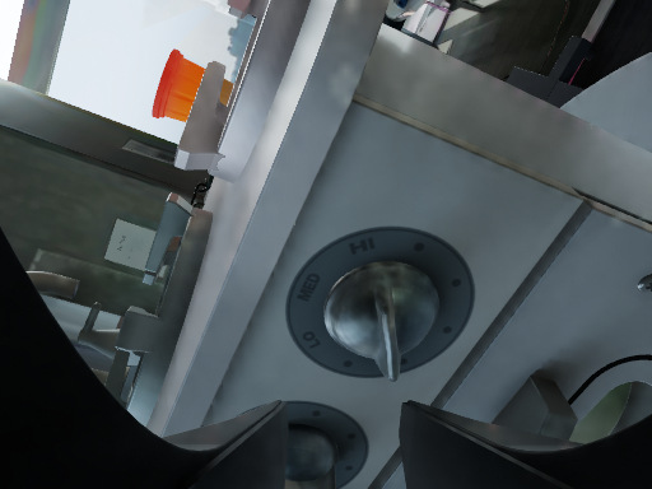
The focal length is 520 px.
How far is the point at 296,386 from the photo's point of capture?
0.18 meters

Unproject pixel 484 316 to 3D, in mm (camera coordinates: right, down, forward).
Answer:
(52, 24, 170)

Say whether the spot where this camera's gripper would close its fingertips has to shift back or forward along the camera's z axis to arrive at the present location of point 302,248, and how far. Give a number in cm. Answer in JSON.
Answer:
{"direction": "forward", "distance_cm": 2.7}

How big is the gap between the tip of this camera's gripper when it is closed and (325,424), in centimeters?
7.3

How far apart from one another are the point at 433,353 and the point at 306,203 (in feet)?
0.24

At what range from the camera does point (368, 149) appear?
13.6 centimetres

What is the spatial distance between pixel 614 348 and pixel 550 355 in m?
0.02

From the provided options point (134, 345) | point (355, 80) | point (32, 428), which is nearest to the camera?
point (32, 428)

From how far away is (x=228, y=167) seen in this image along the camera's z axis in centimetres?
21.0

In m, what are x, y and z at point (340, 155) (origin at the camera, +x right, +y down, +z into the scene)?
(0.004, -0.023, 0.137)

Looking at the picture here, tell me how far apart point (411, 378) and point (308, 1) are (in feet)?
0.43

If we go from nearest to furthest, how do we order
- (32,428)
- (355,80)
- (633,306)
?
(32,428)
(355,80)
(633,306)

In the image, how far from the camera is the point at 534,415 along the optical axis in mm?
175

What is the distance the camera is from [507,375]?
0.599 ft

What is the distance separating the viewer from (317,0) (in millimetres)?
152

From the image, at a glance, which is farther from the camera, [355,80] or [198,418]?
[198,418]

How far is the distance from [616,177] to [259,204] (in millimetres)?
166

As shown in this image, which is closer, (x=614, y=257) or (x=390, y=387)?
(x=614, y=257)

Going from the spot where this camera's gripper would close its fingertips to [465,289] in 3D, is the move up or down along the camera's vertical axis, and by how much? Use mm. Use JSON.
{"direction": "up", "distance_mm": 27}

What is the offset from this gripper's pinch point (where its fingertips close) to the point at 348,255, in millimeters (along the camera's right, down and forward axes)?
(2, -38, 30)

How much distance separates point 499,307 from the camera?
168 millimetres

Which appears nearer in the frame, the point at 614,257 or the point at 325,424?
the point at 614,257

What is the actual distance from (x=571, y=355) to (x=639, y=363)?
0.091 ft

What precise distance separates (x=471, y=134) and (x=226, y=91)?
25.1 cm

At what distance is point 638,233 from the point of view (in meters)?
0.15

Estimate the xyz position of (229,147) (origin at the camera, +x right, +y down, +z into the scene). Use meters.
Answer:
(-0.036, -0.037, 0.197)

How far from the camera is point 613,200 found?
6.63 inches
